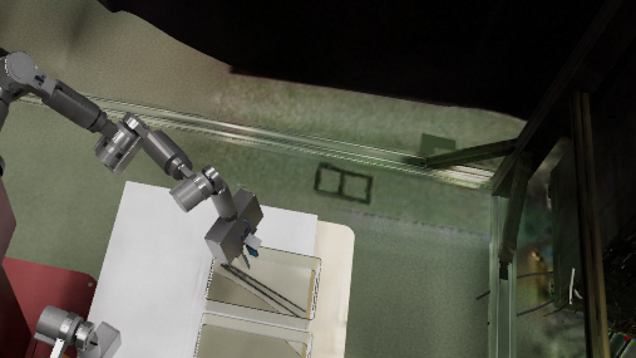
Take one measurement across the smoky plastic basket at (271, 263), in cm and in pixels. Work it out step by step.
Actual size ≈ 26.5 cm
Edge pixels: (209, 273), (317, 294)
Size in the image = sqrt((317 - 209)^2 + (294 - 273)^2) = 110 px
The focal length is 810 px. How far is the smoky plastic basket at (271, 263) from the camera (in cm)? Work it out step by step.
Depth = focal length * actual size / size in the image = 810 * 26.5 / 110 = 195.1 cm
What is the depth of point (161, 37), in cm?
322.1
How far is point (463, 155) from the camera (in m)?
2.83
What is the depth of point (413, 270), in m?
2.72
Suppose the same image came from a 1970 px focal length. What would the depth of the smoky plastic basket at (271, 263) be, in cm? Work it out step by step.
Depth = focal length * actual size / size in the image = 1970 * 26.5 / 110 = 474.6 cm
